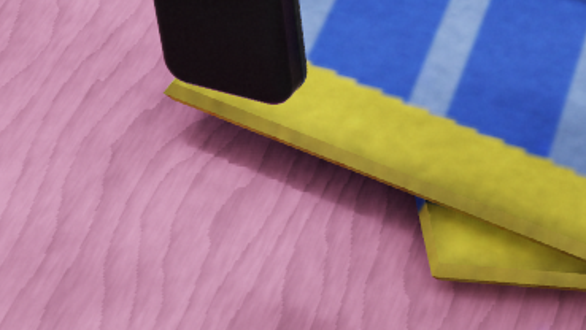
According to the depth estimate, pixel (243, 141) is 306 mm from the camera.
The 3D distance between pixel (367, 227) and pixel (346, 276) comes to 11 mm.
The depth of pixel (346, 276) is 284 mm.
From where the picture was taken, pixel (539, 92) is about 304 mm away.
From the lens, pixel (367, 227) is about 292 mm away.
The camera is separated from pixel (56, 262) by 285 mm.
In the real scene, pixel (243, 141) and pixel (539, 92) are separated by 51 mm, point to point.
